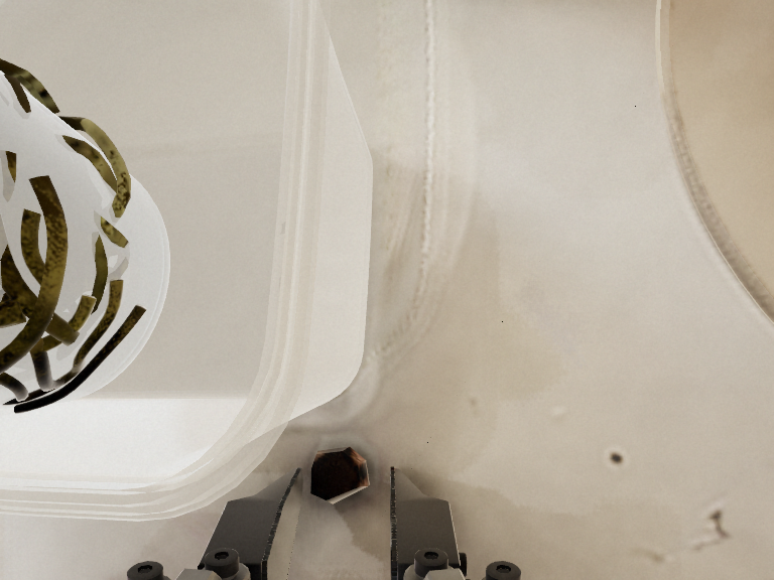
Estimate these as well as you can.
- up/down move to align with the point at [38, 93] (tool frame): 0.104 metres up
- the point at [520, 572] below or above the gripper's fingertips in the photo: below
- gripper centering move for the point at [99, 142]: 0.070 metres left; 0.091 metres up
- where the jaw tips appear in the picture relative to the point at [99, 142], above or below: below
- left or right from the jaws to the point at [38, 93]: left
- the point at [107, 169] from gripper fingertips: 0.108 metres
